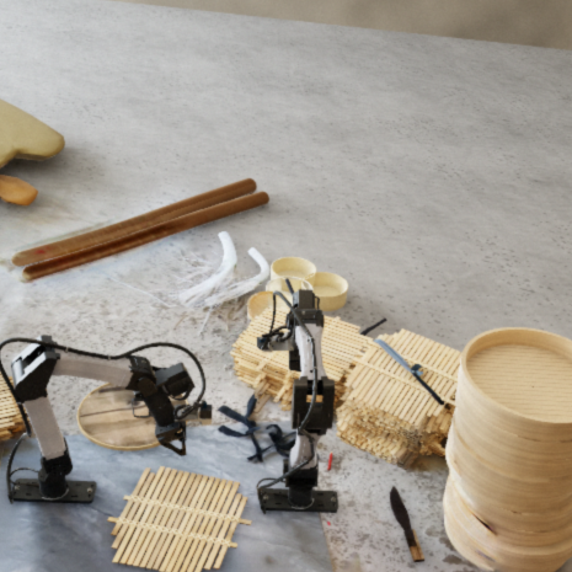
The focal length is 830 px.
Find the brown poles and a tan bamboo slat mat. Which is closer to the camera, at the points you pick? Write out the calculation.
Brown poles: pixel (102, 239), depth ≈ 302.5 cm
Tan bamboo slat mat: pixel (210, 514), depth ≈ 209.1 cm
Compare the depths: 209.1 < 302.5
Answer: tan bamboo slat mat
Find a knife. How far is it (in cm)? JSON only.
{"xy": [416, 552], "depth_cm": 206.7}
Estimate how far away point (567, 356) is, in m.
2.006
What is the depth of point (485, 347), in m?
1.995
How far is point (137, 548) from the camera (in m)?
1.983
